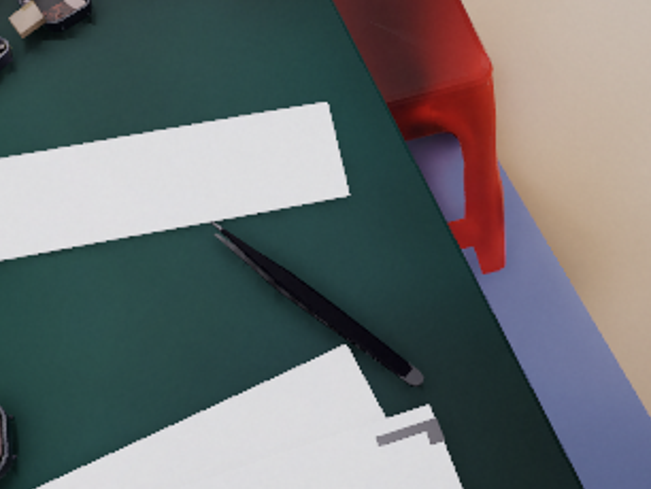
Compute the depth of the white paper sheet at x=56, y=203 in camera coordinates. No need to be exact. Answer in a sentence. Measured from the camera, the white paper sheet at x=56, y=203 is 44 cm away.
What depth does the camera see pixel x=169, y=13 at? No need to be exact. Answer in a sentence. The depth of pixel x=169, y=13 is 52 cm.
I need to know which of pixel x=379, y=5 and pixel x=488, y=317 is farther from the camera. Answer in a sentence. Comparing how far pixel x=379, y=5 and pixel x=488, y=317 are from the camera, the farther is pixel x=379, y=5.
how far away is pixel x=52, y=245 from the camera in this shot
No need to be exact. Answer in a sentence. The camera's distance to pixel x=52, y=245 comes out to 42 cm.
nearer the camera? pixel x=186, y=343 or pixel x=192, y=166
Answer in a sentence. Comparing pixel x=186, y=343 with pixel x=192, y=166, the nearer to the camera is pixel x=186, y=343.
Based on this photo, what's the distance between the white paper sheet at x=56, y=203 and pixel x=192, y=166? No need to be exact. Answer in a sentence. Measured in 3D, the distance from the white paper sheet at x=56, y=203 to pixel x=192, y=166 is 8 cm.
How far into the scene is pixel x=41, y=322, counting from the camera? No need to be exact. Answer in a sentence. Pixel x=41, y=322 is at a depth of 40 cm.
